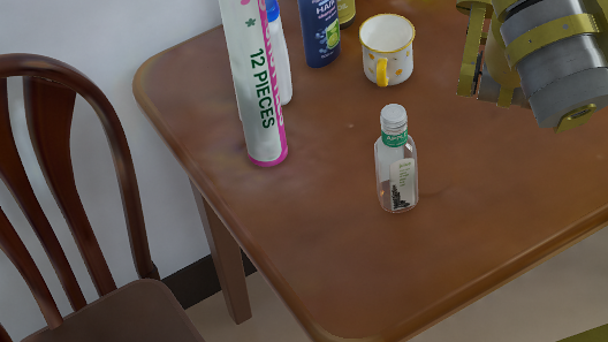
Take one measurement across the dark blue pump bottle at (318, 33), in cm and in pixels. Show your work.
True size ≈ 7.0 cm
Endpoints: (301, 35), (339, 31)
Size in pixels = √((339 - 301)² + (35 - 31)²) = 38 px
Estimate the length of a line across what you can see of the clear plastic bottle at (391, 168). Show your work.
True size ≈ 6.9 cm
Endpoints: (375, 170), (417, 167)
Size in pixels = √((417 - 375)² + (170 - 167)²) = 42 px
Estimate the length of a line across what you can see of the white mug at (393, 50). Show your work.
True size ≈ 8.7 cm
Endpoints: (363, 50), (411, 50)
Size in pixels = 411 - 363 = 48 px
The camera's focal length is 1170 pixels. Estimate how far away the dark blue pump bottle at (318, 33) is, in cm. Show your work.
Distance from the camera = focal length × true size / size in pixels = 1170 × 7.0 / 38 = 215.5 cm
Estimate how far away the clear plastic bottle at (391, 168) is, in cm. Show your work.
Distance from the camera = focal length × true size / size in pixels = 1170 × 6.9 / 42 = 192.2 cm
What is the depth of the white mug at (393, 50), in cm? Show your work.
Distance from the camera = focal length × true size / size in pixels = 1170 × 8.7 / 48 = 212.1 cm
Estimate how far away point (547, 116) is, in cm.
128.0
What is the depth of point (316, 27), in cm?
209.1
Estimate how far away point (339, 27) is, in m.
2.141
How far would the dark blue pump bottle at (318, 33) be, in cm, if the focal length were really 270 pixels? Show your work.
Distance from the camera = focal length × true size / size in pixels = 270 × 7.0 / 38 = 49.7 cm
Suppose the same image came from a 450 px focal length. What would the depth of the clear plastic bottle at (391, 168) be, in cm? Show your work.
Distance from the camera = focal length × true size / size in pixels = 450 × 6.9 / 42 = 73.9 cm
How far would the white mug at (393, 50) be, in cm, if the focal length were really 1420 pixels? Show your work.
Distance from the camera = focal length × true size / size in pixels = 1420 × 8.7 / 48 = 257.4 cm
